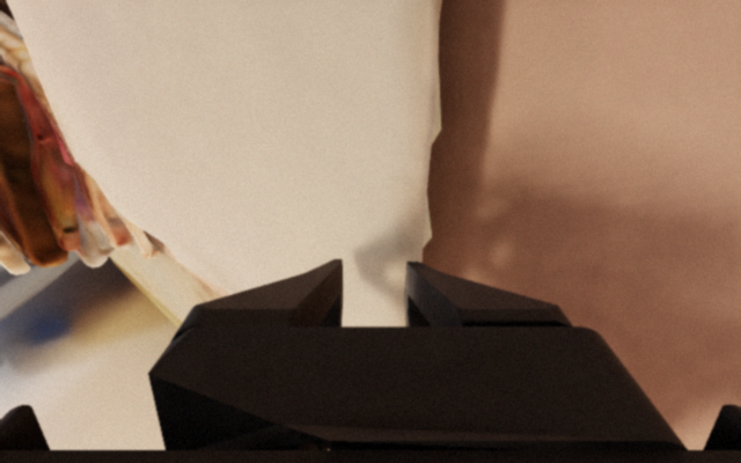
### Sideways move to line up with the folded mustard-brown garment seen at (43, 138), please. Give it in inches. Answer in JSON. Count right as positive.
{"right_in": -10.9}

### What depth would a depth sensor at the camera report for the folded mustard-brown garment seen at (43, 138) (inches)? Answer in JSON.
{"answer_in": 14.6}

